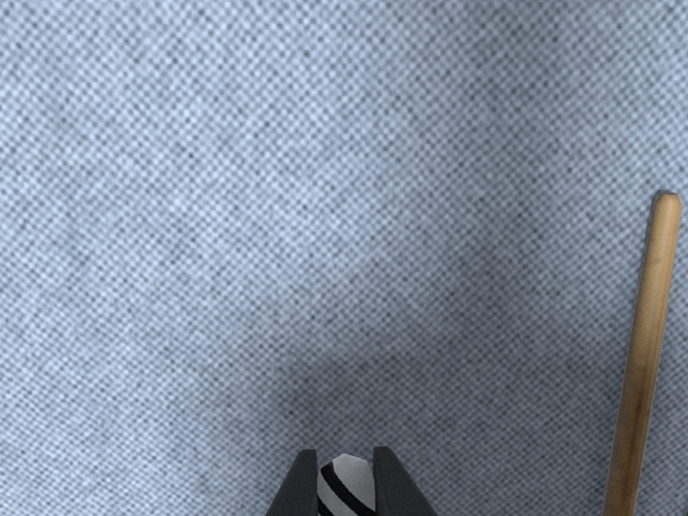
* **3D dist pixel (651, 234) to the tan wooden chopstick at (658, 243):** 0.2 cm
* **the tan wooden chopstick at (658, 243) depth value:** 10.3 cm
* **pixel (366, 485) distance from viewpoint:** 10.1 cm
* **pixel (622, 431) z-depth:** 11.7 cm
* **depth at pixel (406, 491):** 8.5 cm
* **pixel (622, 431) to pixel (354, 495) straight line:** 6.0 cm
